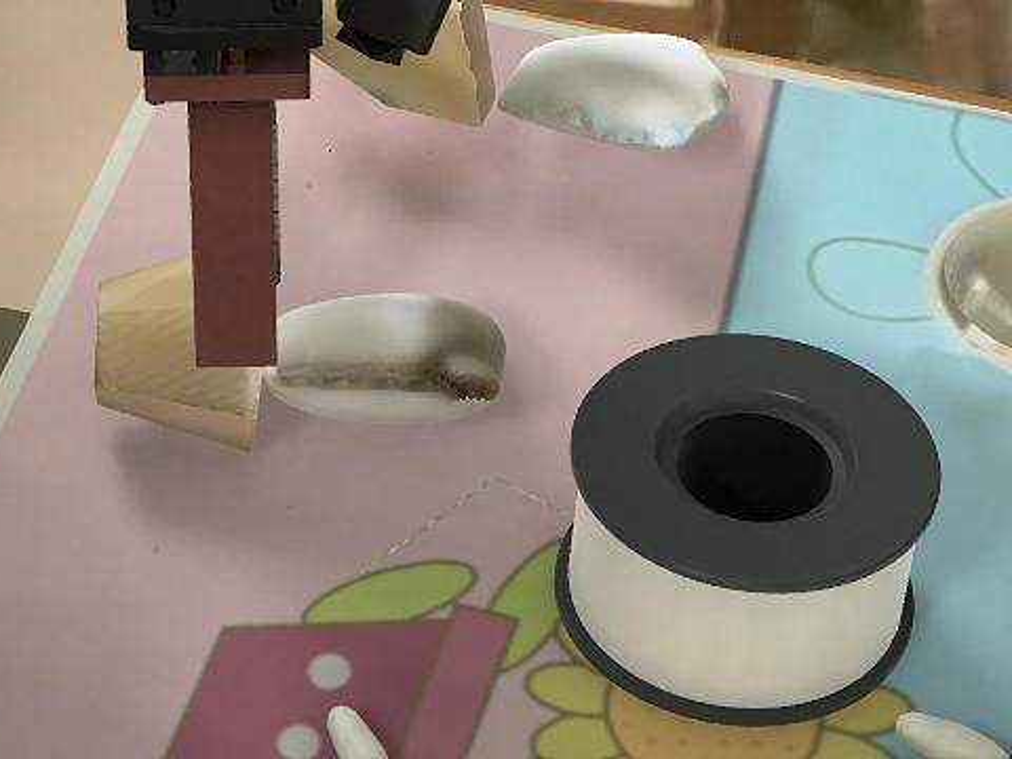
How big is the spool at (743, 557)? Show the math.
Physical size ≈ 9.6 cm
Edge pixels: (724, 724), (769, 337)
Size in the image = √((769 − 724)² + (724 − 337)²) = 390 px
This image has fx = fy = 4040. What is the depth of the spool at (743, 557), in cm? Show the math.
Distance = focal length × physical size ÷ size in the image = 4040 × 9.6 ÷ 390 = 99.4 cm
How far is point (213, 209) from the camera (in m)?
0.94
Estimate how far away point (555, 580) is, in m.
0.96
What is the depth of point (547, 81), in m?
1.06
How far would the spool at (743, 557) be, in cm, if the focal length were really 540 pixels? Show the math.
Distance = focal length × physical size ÷ size in the image = 540 × 9.6 ÷ 390 = 13.3 cm
